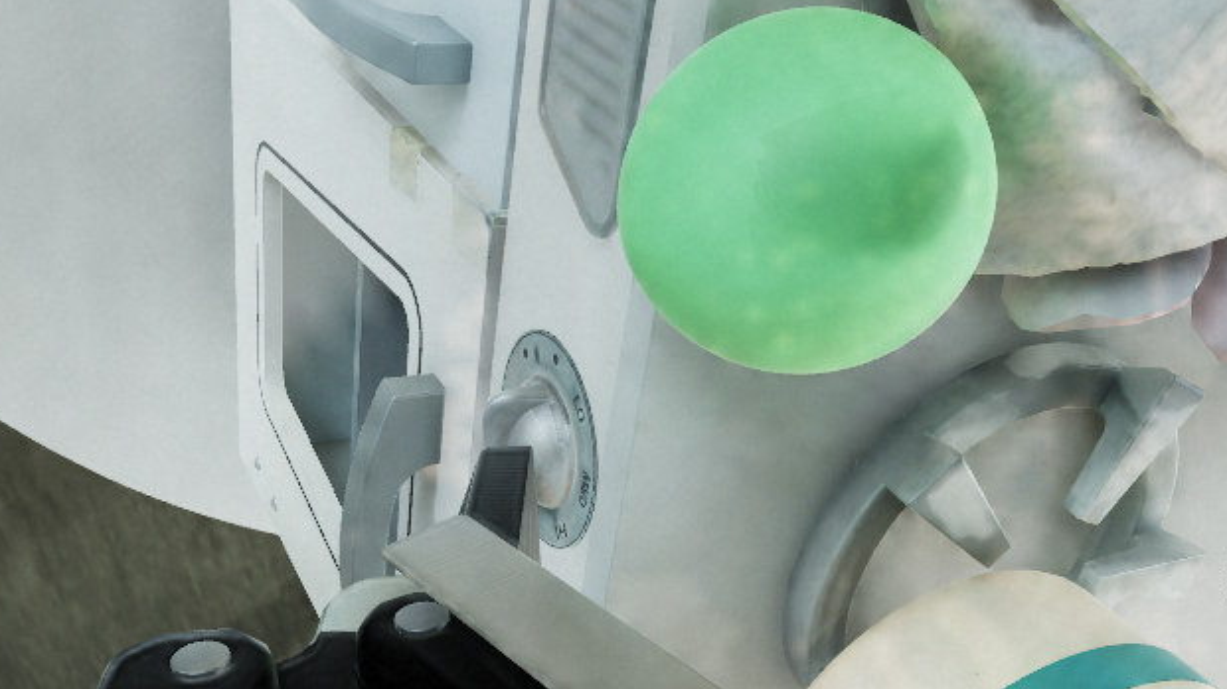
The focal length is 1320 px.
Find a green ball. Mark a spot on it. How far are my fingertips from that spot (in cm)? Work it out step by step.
Where the fingertips would meet: at (869, 465), depth: about 17.4 cm
Green ball: at (736, 180), depth: about 21.7 cm
Forward = object depth - fingertip depth = 21.7 - 17.4 = 4.3 cm
Right of the fingertips: about -1.3 cm
Down from the fingertips: about -4.8 cm
Total distance = sqrt(forward^2 + right^2 + down^2) = sqrt(4.3^2 + (-1.3)^2 + (-4.8)^2) = 6.6 cm
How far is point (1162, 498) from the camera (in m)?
0.398
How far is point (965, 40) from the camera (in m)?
0.238
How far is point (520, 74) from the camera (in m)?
0.343
